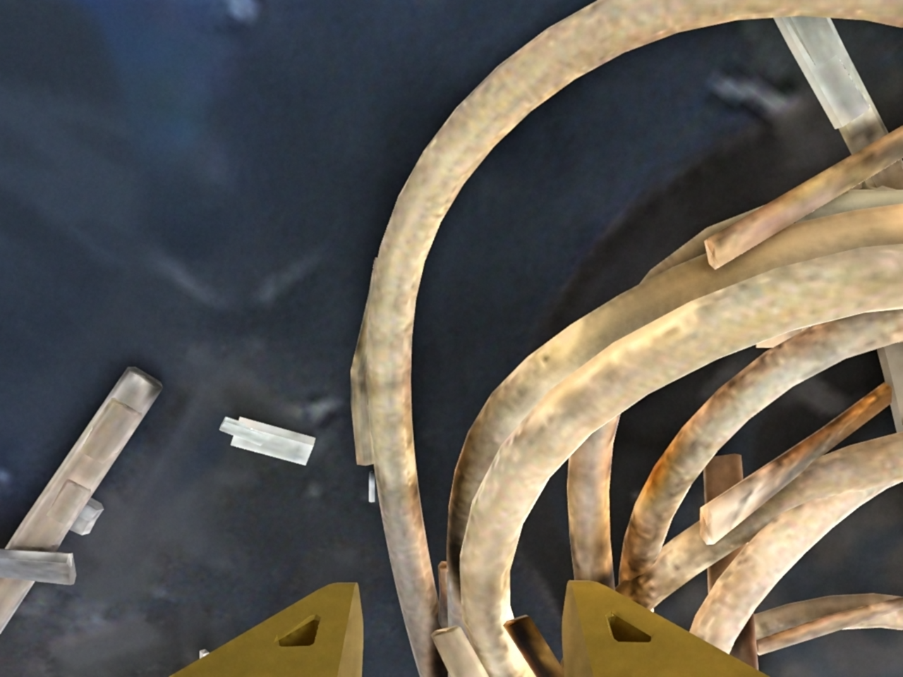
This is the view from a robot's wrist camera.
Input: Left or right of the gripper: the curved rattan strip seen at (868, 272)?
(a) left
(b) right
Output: (b) right
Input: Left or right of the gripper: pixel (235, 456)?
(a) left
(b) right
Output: (a) left
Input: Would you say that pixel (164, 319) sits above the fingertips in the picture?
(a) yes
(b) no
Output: (a) yes
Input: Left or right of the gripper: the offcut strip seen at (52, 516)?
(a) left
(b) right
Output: (a) left
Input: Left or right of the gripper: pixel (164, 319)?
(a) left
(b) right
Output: (a) left
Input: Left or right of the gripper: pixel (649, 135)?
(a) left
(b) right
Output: (b) right
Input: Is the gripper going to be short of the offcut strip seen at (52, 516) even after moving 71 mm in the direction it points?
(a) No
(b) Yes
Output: (a) No
